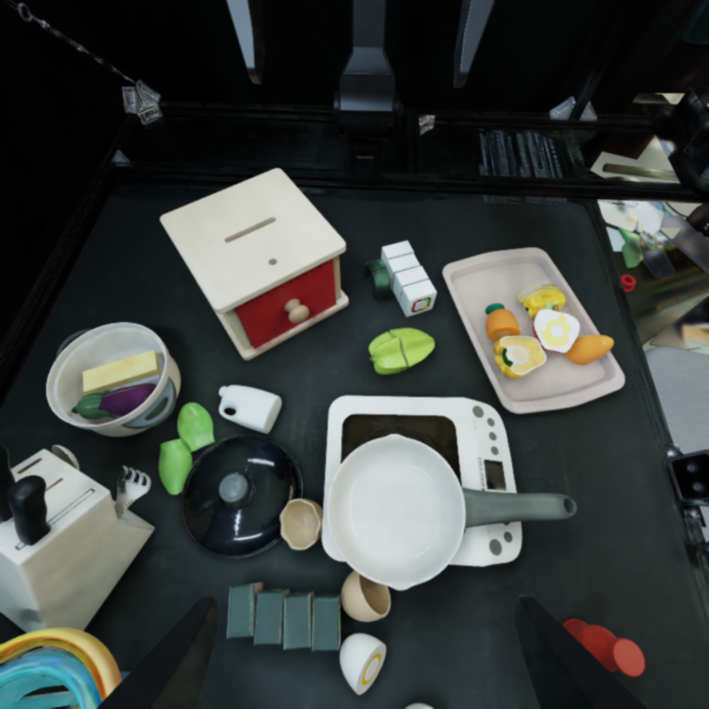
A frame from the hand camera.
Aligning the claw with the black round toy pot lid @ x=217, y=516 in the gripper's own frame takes 0.13 metres left and 0.15 metres down.
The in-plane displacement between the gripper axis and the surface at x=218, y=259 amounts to 0.14 metres left and 0.08 metres up.
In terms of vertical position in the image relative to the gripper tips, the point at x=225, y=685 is further down.
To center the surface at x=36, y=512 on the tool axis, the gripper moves 0.20 metres left and 0.06 metres down.
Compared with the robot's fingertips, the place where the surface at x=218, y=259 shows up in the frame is higher.
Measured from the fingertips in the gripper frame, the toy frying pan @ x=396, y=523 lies 0.03 metres right, 0.14 metres down and 0.20 metres forward.
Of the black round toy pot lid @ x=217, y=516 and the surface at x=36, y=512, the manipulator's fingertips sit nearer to the surface at x=36, y=512.
